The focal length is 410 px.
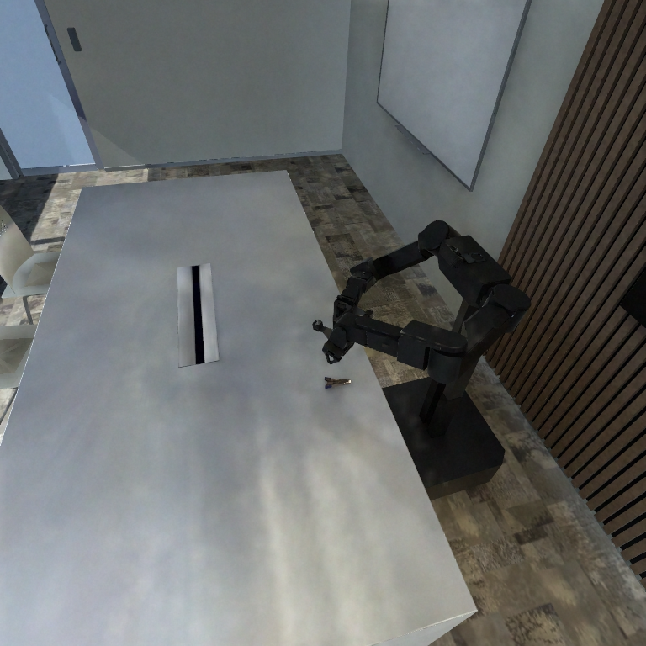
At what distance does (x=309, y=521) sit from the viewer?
3.575ft

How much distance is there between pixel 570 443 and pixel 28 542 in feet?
7.852

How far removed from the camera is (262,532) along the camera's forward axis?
106.7 centimetres

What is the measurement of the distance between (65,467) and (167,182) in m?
1.783

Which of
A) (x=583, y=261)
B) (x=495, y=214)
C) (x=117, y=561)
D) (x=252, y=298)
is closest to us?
(x=117, y=561)

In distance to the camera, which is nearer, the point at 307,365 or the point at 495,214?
the point at 307,365

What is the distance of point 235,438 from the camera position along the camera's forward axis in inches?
49.37

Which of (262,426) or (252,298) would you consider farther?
(252,298)

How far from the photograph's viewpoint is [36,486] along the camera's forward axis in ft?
3.717

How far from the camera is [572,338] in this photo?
204.4cm

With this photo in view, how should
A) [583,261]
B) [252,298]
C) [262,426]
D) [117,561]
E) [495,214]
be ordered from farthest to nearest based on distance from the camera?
[495,214]
[583,261]
[252,298]
[262,426]
[117,561]

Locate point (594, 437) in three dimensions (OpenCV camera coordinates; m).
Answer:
(1.360, 0.576, 2.034)

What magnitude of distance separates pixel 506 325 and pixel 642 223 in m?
0.944

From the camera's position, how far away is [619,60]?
1.597 metres

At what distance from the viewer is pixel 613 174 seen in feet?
5.562

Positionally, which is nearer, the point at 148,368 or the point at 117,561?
the point at 117,561

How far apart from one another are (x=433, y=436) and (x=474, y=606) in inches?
47.30

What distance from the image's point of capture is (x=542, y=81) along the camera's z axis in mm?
2013

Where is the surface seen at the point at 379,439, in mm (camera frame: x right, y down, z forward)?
(177, 364, 1267)

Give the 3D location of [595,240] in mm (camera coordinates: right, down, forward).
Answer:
(1229, -369, 1827)

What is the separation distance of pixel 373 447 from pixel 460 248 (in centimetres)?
73.8

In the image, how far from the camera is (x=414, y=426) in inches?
86.50

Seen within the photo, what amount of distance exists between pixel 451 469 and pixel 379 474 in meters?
1.009
